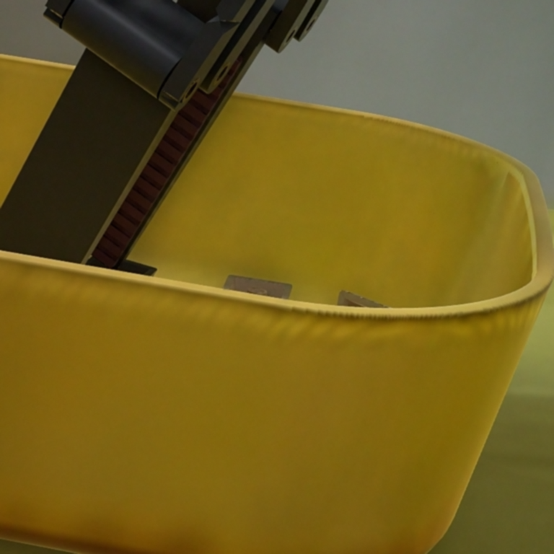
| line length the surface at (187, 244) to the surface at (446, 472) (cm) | 14.8 |
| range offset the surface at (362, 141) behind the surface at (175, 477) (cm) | 12.9 |
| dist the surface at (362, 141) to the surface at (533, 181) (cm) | 6.2 |
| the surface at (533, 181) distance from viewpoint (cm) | 31.3 |
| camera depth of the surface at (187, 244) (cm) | 37.3 |
